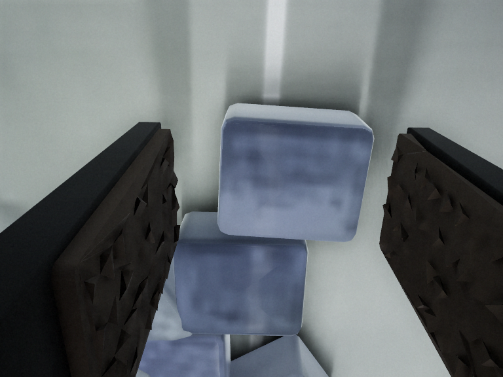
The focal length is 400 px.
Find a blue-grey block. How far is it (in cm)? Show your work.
Location: (270, 180)
Opposite edges: (219, 168), (366, 178)
Size in the image = sqrt((366 - 219)^2 + (178 - 168)^2) = 147 px
True size ≈ 3.1 cm
Distance = focal length * true size / size in the image = 400 * 3.1 / 147 = 8.4 cm
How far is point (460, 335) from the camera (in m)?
0.051
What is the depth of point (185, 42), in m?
0.092
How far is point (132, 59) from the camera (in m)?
0.093
